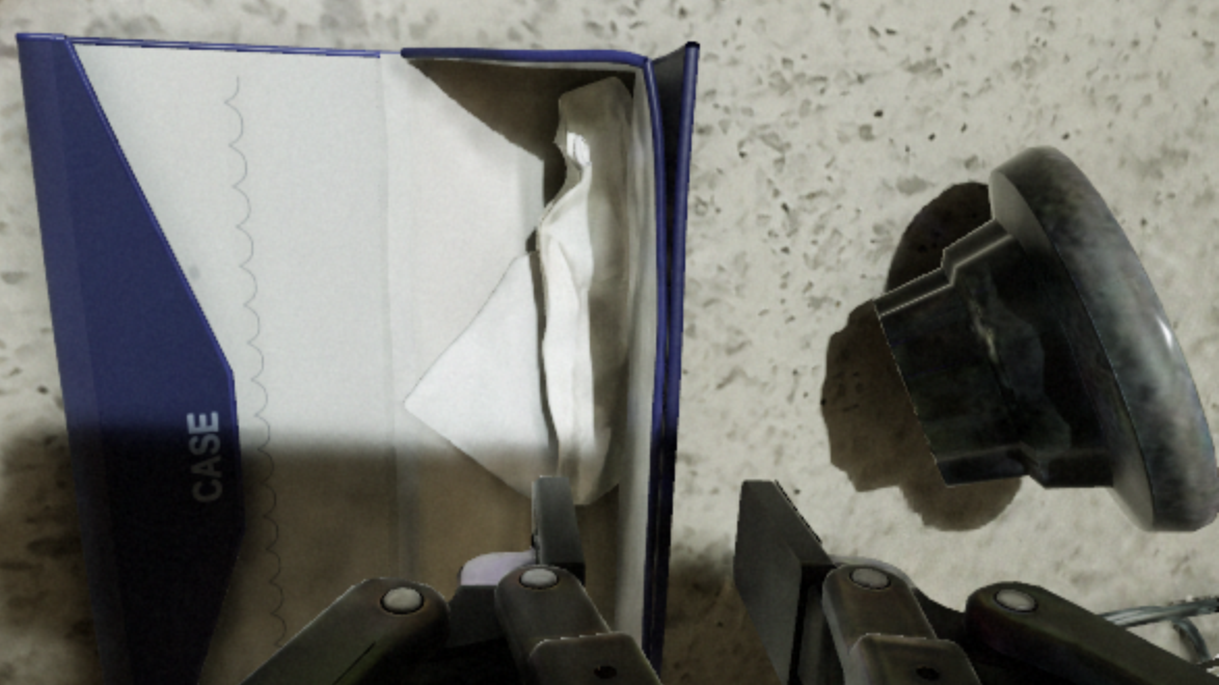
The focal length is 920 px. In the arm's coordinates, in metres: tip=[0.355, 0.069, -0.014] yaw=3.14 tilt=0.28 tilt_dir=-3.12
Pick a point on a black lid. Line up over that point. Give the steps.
Black lid: pixel (1085, 322)
Going straight down, the gripper lands at: (581, 457)
Error right in the image ~ 0.087 m
Error up in the image ~ 0.038 m
Image right, in the arm's axes = (cos(yaw), sin(yaw)) = (cos(3.14), sin(3.14)) = (-1.000, 0.002)
Image up, in the arm's axes = (-sin(yaw), cos(yaw)) = (-0.002, -1.000)
Move = error right * image right + error up * image up = 0.087 * (-1.000, 0.002) + 0.038 * (-0.002, -1.000) = (-0.087, -0.038) m
New position = tip + move = (0.355, 0.069) + (-0.087, -0.038) = (0.268, 0.031) m
Distance to move = sqrt((-0.087)**2 + (-0.038)**2) = 0.095 m
Lined up to begin with (within 0.02 m)? 0.095 >= 0.02, so no
